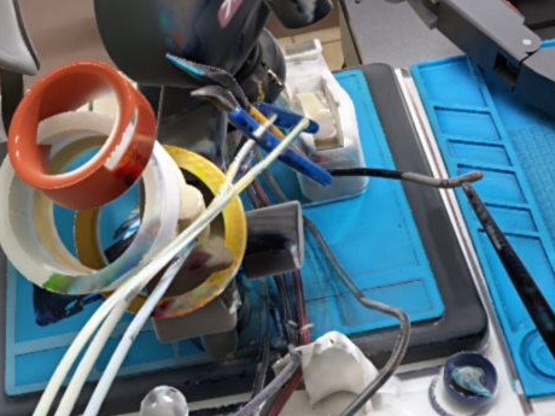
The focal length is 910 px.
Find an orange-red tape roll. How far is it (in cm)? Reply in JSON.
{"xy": [121, 145], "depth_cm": 44.7}
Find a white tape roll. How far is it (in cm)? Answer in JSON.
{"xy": [163, 221], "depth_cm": 47.0}
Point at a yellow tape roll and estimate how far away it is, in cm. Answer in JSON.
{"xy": [170, 304], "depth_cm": 52.0}
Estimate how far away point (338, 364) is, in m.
0.59
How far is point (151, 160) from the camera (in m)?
0.47
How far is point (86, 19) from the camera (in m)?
2.26
